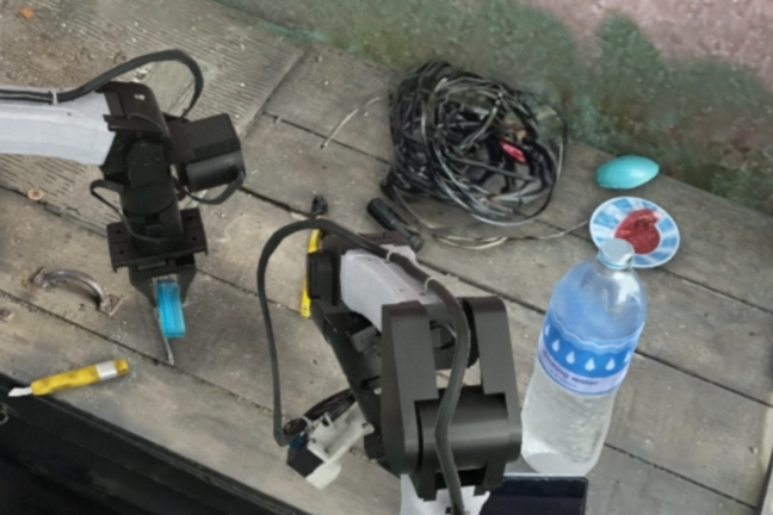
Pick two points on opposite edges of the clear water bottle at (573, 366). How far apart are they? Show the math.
Physical span ≈ 8.3 cm
Opposite edges: (537, 354), (620, 382)
Span in pixels = √((620 - 537)² + (382 - 354)²) = 88 px
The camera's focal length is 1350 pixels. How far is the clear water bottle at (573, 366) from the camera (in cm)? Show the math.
Distance from the camera = focal length × physical span / span in pixels = 1350 × 8.3 / 88 = 127.3 cm
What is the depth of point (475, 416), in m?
0.98
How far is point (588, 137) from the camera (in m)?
1.76
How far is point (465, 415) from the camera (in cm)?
98.4
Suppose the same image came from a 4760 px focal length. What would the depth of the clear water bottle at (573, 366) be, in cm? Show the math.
Distance from the camera = focal length × physical span / span in pixels = 4760 × 8.3 / 88 = 449.0 cm
